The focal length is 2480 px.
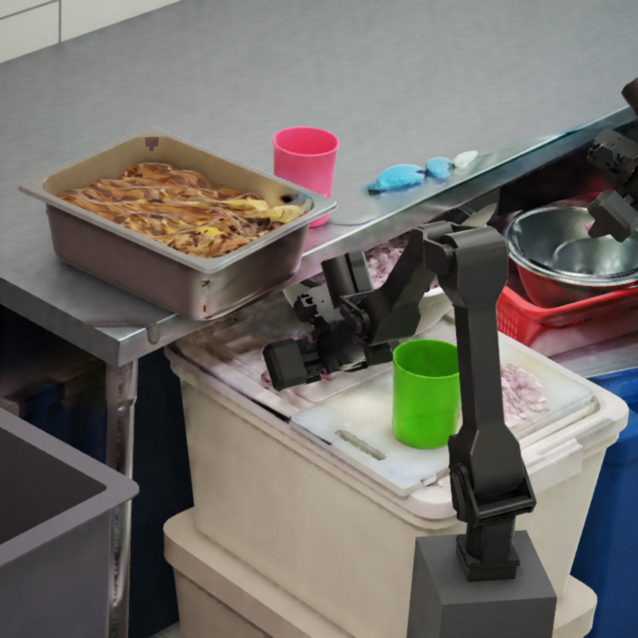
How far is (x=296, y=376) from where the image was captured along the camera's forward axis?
320.2 centimetres

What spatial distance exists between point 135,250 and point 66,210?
106mm

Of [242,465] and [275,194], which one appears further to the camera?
[242,465]

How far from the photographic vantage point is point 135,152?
327.5 centimetres

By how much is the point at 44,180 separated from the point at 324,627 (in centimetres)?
73.5

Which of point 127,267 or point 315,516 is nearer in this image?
point 127,267

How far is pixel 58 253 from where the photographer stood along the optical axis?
3.160 m

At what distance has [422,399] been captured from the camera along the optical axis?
3.137 meters

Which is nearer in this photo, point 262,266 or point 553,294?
point 262,266

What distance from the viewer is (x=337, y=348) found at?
3175mm

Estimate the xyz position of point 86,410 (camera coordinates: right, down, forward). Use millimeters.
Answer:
(-329, 130, 3518)

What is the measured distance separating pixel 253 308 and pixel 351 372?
21.3 centimetres

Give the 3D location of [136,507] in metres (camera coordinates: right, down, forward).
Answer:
(-0.271, 0.281, 3.694)

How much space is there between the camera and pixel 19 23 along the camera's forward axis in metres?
3.699

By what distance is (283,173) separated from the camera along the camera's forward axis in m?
3.256

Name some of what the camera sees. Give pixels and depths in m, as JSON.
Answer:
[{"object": "white cutting board", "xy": [348, 414], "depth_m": 3.242}, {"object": "steel food pan", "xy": [270, 265], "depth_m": 3.095}]

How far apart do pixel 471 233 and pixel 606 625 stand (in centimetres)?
101.2

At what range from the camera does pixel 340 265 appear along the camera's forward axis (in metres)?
3.147
